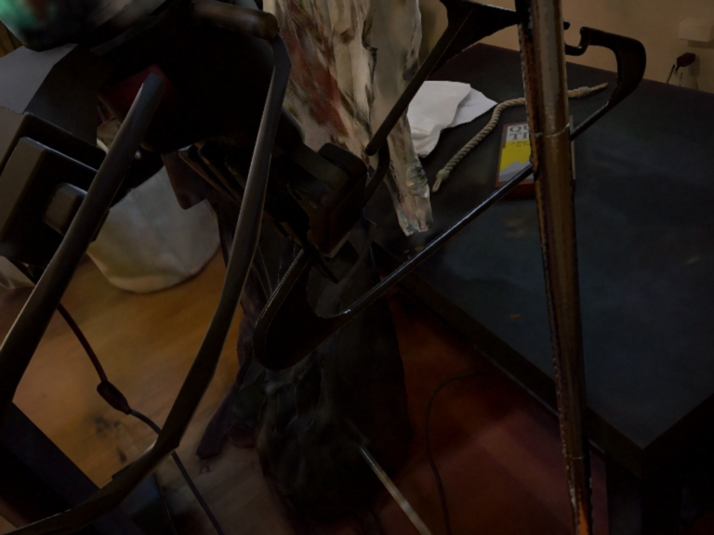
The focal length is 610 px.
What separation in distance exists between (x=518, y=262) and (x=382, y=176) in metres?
0.44

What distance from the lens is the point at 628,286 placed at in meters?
0.66

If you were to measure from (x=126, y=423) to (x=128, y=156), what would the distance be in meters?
1.37

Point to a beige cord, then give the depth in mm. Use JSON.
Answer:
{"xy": [455, 160], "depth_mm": 948}

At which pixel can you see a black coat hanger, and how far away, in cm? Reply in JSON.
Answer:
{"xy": [290, 317], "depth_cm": 33.1}

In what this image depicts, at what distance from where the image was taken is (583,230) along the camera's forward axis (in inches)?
29.54

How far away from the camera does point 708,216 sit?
70.8 centimetres

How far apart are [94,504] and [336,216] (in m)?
0.15

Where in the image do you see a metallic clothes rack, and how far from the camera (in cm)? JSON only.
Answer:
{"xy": [549, 54], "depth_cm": 34.5}

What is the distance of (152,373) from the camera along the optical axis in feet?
4.86

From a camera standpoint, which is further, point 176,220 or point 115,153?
point 176,220

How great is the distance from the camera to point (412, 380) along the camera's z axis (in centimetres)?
123.8

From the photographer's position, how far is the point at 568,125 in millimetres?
379

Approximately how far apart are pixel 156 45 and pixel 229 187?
9.5 cm

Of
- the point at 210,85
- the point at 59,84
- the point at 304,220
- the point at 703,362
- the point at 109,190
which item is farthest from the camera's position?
the point at 703,362

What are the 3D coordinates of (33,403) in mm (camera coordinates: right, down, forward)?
(-811, 342, 1518)

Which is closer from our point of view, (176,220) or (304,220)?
(304,220)

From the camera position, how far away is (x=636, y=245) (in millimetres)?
704

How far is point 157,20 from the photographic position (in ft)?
0.68

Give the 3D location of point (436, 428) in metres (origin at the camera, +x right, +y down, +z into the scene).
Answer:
(0.149, 0.302, 1.131)
